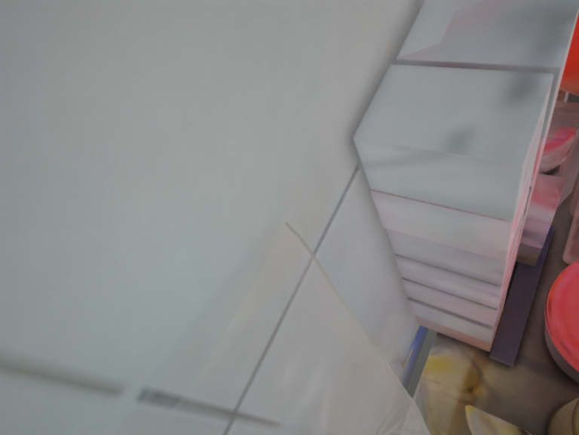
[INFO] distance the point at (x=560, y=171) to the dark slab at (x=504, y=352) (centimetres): 21
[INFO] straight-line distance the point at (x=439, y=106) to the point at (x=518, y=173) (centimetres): 5
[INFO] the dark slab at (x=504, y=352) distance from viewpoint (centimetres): 46
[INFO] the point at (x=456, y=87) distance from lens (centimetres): 22
